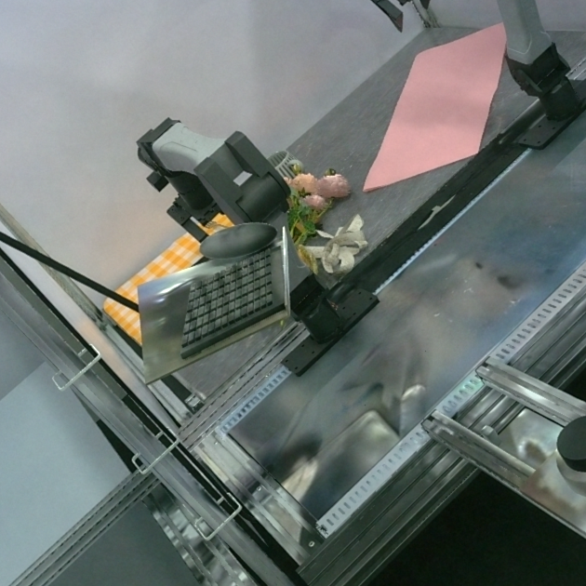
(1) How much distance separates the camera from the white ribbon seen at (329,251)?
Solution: 1.93 m
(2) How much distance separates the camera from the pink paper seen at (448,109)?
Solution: 2.14 m
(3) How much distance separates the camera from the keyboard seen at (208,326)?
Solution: 1.12 m
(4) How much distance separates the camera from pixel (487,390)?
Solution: 1.40 m
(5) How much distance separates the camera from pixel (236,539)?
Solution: 1.53 m
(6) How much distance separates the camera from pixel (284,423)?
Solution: 1.61 m
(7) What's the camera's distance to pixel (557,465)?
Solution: 1.12 m
